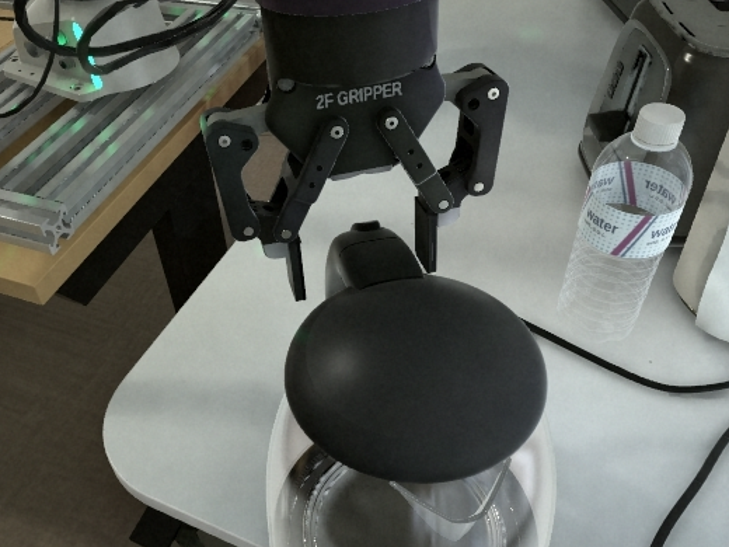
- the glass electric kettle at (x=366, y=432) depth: 27.4 cm
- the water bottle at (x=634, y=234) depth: 49.7 cm
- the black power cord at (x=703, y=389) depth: 54.0 cm
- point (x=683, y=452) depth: 51.1 cm
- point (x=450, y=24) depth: 101.7 cm
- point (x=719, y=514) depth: 47.7 cm
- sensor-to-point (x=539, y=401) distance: 29.2 cm
